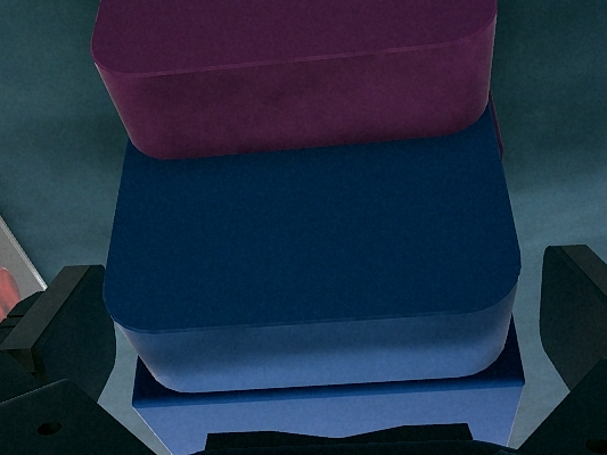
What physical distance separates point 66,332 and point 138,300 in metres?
0.02

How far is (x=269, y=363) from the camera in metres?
0.11

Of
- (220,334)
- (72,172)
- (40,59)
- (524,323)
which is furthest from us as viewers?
(524,323)

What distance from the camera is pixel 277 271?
0.353 ft

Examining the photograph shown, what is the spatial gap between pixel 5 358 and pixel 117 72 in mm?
44

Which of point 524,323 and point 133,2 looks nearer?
point 133,2

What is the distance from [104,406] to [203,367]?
19.1cm

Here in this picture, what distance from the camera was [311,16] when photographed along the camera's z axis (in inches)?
4.32

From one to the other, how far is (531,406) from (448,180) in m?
0.21

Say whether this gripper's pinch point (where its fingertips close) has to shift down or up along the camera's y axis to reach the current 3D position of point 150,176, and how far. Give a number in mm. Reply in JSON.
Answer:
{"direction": "up", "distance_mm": 21}

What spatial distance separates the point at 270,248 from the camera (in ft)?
0.36

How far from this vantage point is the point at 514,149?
0.547ft

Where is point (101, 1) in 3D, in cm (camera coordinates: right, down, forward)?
(-3.1, -3.5, 11.8)

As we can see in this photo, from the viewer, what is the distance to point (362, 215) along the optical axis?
0.11 m

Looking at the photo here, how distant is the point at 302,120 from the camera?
4.52 inches

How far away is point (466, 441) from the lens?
0.280 feet

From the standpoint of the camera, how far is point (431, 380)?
0.12m

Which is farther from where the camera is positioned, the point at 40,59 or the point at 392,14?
the point at 40,59

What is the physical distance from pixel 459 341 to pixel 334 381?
0.072 feet

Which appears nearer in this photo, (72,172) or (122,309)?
(122,309)

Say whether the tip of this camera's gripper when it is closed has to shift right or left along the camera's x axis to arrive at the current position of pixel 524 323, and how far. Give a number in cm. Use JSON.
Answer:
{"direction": "right", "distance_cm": 6.4}

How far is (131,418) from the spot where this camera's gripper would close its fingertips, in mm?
173

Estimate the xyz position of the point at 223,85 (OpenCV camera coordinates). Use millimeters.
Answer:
(-11, -20, 109)

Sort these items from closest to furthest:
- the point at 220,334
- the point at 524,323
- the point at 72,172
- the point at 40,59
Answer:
the point at 220,334
the point at 40,59
the point at 72,172
the point at 524,323

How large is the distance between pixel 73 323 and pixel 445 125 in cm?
6.9

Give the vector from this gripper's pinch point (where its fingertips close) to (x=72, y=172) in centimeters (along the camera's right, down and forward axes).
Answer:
(-5.7, -2.5, 1.7)

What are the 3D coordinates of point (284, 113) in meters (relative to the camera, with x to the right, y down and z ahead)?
(-0.003, -0.017, 0.114)
